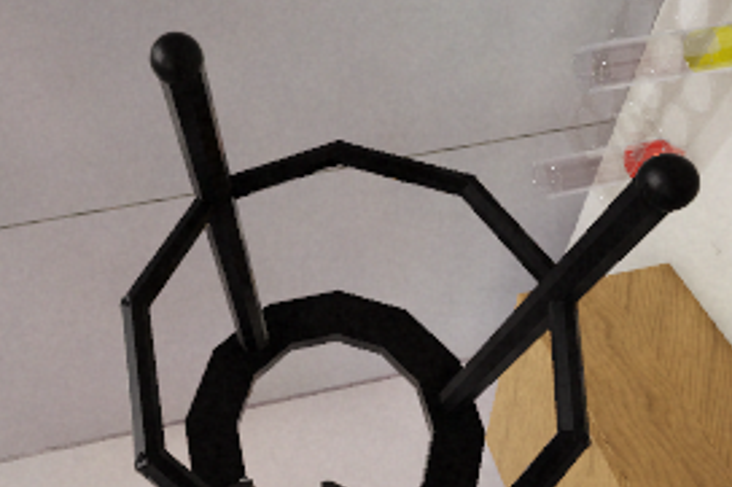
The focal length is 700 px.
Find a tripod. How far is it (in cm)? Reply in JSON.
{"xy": [213, 426], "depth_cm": 22.0}
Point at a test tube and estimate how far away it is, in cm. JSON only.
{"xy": [612, 57], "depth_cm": 41.6}
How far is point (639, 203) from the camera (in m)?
0.130
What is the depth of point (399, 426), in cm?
87.3
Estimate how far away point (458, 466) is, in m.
0.216
